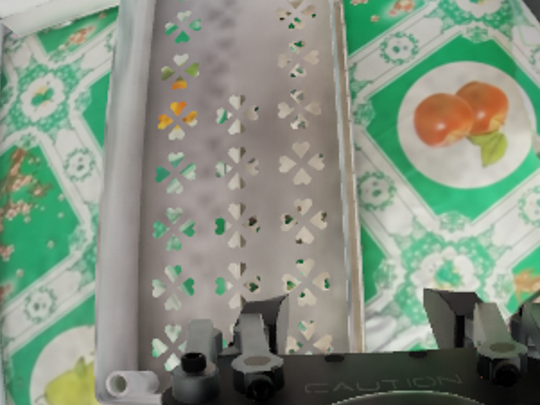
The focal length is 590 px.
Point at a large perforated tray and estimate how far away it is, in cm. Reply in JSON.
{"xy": [122, 352], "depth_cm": 22.8}
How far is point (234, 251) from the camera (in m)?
0.250
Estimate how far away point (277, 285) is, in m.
0.243
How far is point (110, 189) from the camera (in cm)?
23.4
